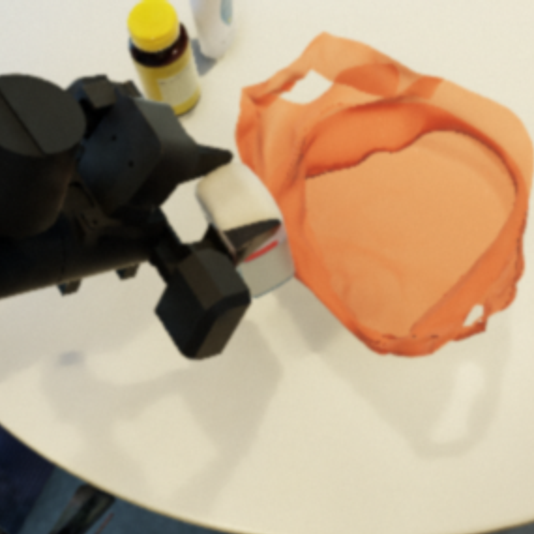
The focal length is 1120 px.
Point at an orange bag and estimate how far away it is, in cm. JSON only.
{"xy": [364, 197], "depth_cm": 91.1}
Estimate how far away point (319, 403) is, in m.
0.860
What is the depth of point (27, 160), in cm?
53.7
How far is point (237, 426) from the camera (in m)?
0.865
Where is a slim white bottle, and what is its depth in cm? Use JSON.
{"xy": [216, 14], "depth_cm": 92.9}
